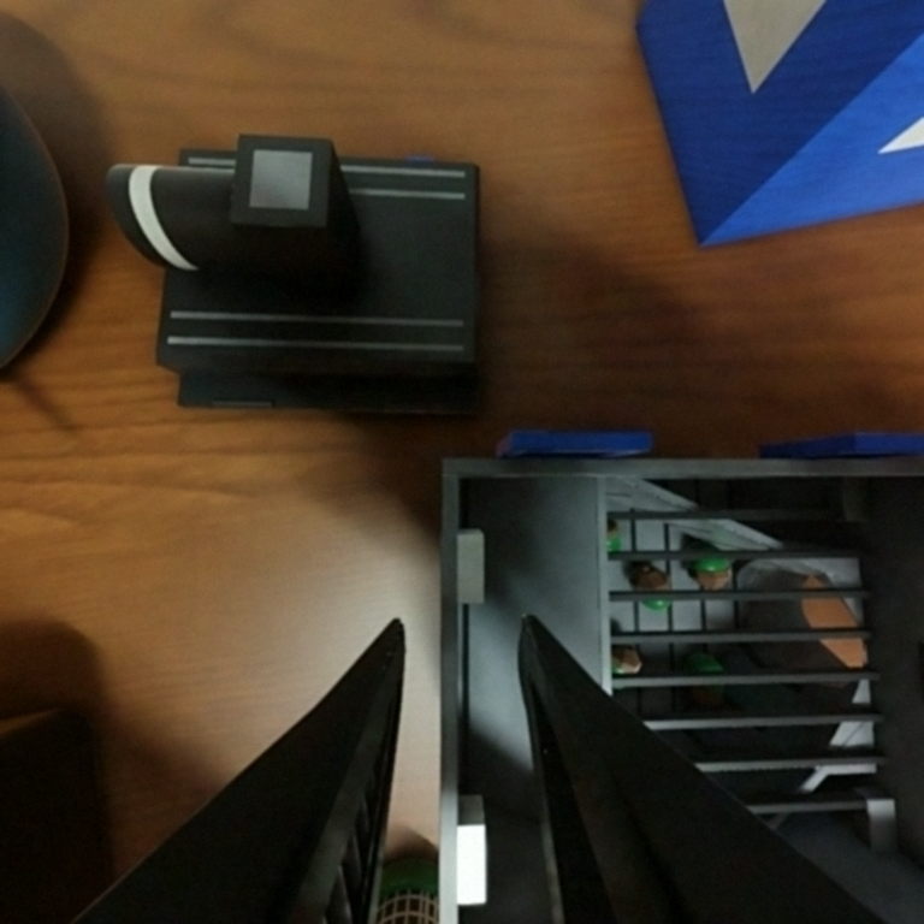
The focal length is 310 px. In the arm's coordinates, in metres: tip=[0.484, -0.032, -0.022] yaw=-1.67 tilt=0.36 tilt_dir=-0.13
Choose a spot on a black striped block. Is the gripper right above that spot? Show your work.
Black striped block: pixel (253, 325)
Spot straight below the gripper: (457, 602)
Error right in the image ≈ -0.084 m
Error up in the image ≈ 0.109 m
Image right, in the arm's axes = (cos(yaw), sin(yaw)) = (cos(-1.67), sin(-1.67)) = (-0.099, -0.995)
Image up, in the arm's axes = (-sin(yaw), cos(yaw)) = (0.995, -0.099)
Move = error right · image right + error up · image up = -0.084 · (-0.099, -0.995) + 0.109 · (0.995, -0.099) = (0.117, 0.073) m
Goal = tip + move = (0.484, -0.032) + (0.117, 0.073) = (0.601, 0.041) m
Distance to move = √(0.117² + 0.073²) = 0.138 m
Lined up (within 0.02 m)? 0.138 ≥ 0.02, so no
